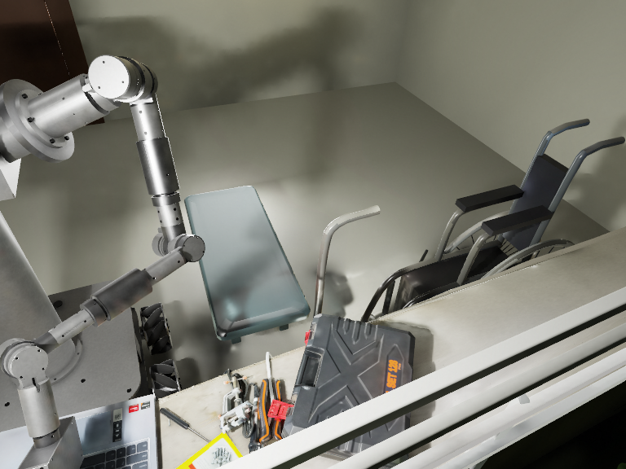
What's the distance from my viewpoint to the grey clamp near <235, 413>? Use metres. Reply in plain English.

0.87 m.

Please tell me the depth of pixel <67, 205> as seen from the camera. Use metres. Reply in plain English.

The camera is 2.27 m from pixel <67, 205>.

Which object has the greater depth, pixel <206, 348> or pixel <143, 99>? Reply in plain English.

That would be pixel <206, 348>.

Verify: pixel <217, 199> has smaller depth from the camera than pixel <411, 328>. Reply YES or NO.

NO

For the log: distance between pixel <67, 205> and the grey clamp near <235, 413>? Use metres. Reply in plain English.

I'd say 1.88 m.

